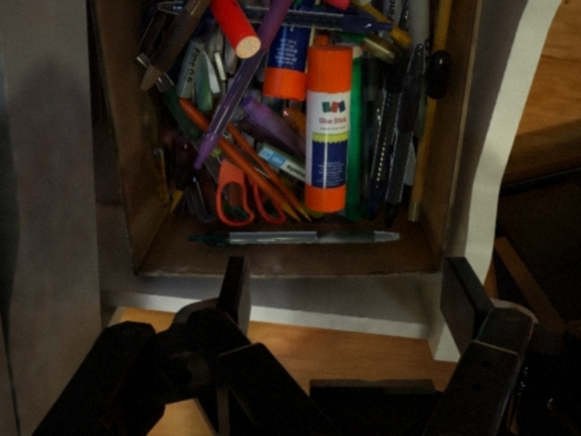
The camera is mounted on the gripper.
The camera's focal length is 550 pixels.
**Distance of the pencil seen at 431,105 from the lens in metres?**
0.342m

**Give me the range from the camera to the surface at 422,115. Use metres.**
0.345m

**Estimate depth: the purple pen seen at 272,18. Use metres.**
0.316m

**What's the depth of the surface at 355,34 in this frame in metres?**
0.331m

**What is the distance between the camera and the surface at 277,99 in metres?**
0.373m

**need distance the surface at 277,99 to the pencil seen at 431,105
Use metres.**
0.102m

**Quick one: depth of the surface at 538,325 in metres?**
0.155m

